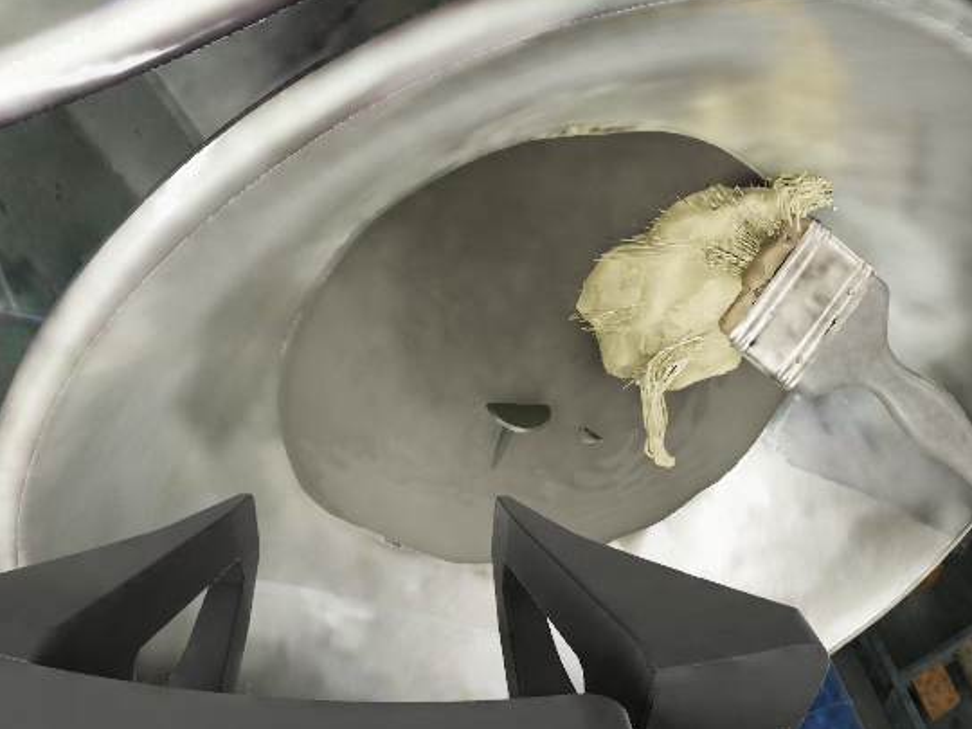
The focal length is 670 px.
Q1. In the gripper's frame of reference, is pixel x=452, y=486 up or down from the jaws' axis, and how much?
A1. For the arm to point straight at pixel x=452, y=486, its up/down shift in the gripper's own frame is 2.2 inches down.

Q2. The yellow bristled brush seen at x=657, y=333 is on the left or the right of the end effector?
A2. Right, judging by the image.

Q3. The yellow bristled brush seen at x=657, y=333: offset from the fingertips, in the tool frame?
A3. You'd move 3.2 inches right, 0.6 inches up and 2.8 inches forward.

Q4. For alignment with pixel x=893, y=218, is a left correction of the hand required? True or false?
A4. False.

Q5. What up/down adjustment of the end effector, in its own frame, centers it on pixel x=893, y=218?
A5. The up/down move of the end effector in its own frame that lines it up with pixel x=893, y=218 is 2.2 inches up.

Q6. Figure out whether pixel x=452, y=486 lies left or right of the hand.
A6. My answer: right.

